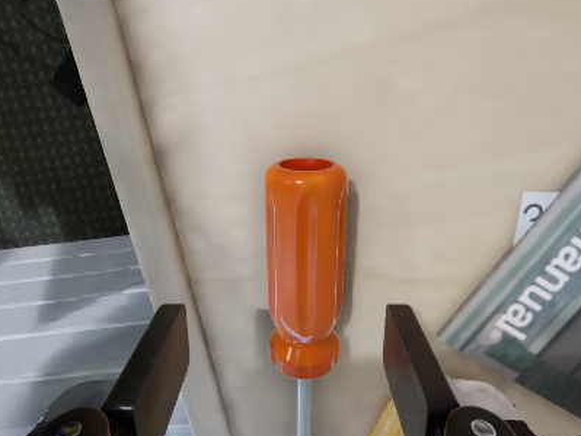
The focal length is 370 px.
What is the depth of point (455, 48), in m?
0.14
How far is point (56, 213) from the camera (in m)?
0.91
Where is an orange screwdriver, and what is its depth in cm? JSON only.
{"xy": [307, 320], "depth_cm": 13.9}
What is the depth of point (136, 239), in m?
0.16
